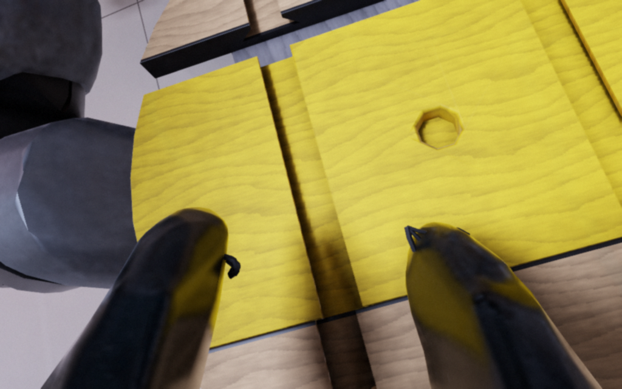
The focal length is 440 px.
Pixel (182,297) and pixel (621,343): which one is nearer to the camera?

Pixel (182,297).

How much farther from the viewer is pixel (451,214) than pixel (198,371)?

54 mm.

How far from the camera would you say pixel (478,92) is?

129 mm.

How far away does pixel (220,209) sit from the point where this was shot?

135 mm.

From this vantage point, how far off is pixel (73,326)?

939 mm.

